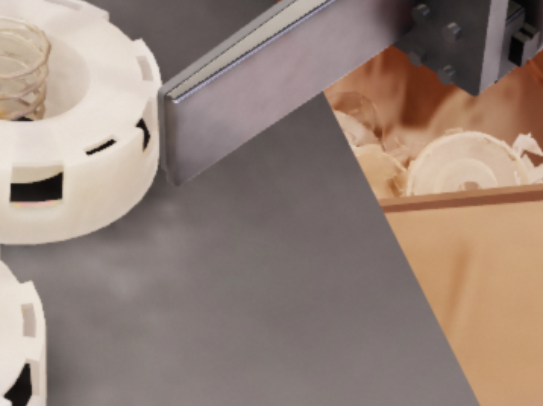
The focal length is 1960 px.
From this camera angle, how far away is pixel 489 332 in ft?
3.103

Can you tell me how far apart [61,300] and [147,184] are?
0.040m

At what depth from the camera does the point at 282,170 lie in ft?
1.463

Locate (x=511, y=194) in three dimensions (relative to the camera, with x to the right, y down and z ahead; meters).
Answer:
(0.124, -0.004, 1.017)

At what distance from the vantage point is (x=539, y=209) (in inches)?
39.92

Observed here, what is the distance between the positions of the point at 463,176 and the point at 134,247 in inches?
25.07

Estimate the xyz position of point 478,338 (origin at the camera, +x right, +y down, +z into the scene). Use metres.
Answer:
(0.099, 0.065, 0.942)

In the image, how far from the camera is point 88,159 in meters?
0.409

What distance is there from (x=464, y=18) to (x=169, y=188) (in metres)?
0.082

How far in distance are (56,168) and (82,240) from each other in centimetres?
2.0

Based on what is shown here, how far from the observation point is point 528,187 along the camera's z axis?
1.021 m

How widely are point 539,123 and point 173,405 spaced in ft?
2.376

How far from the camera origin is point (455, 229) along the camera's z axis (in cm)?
99.3

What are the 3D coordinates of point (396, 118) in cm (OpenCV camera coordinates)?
(8.0, -5.4, 126.1)

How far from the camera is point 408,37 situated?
41.0 cm

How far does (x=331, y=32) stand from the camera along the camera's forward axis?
385mm

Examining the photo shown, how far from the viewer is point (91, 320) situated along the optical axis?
0.403 m
